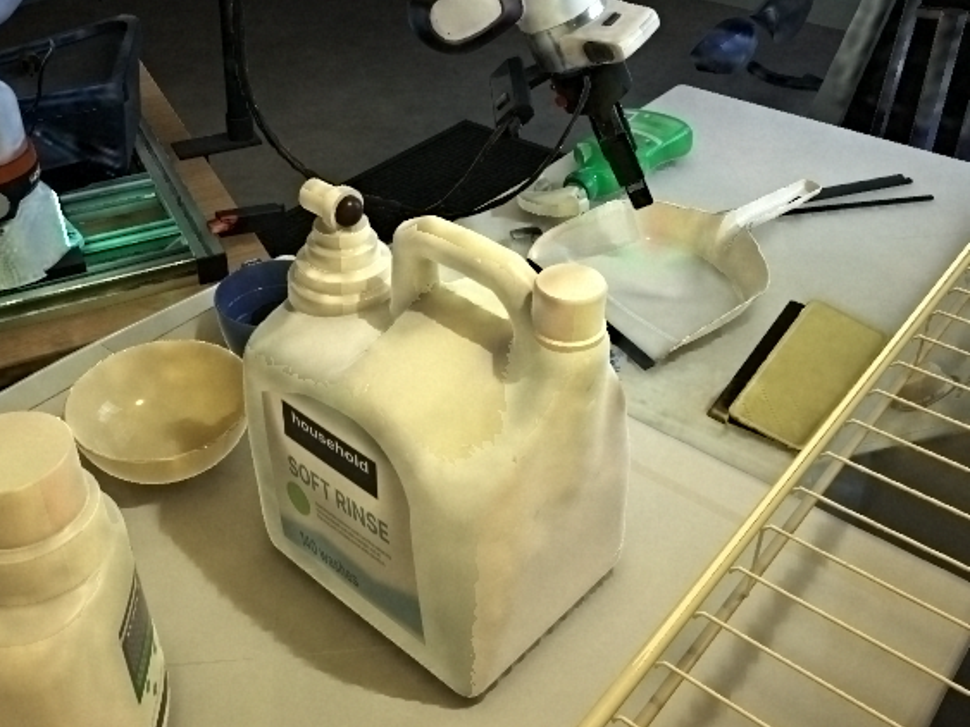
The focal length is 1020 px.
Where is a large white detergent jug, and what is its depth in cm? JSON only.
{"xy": [486, 453], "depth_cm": 53.1}
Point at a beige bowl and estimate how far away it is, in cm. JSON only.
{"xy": [162, 395], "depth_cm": 83.6}
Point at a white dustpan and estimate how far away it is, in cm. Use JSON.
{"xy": [717, 276], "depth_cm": 115.0}
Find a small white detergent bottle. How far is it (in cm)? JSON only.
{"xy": [59, 615], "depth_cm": 47.2}
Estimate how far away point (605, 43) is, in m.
0.954
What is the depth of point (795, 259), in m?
1.189
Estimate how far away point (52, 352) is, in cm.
121.4
